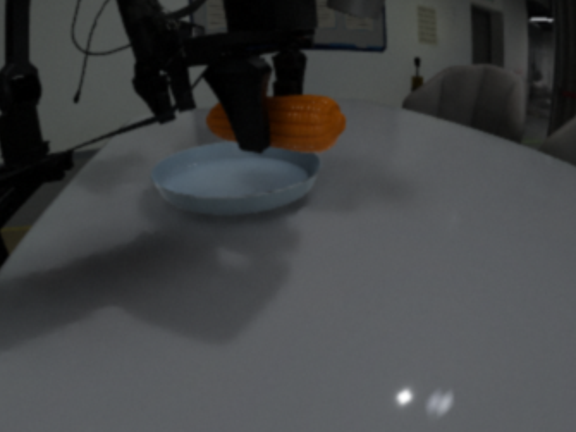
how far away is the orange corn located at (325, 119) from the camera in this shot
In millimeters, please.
210 millimetres.
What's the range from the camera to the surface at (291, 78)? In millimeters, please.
253 millimetres.
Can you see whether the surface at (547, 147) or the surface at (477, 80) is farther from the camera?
The surface at (477, 80).
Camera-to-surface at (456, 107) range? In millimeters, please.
912 millimetres.
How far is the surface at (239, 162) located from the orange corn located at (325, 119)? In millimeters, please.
188 millimetres.
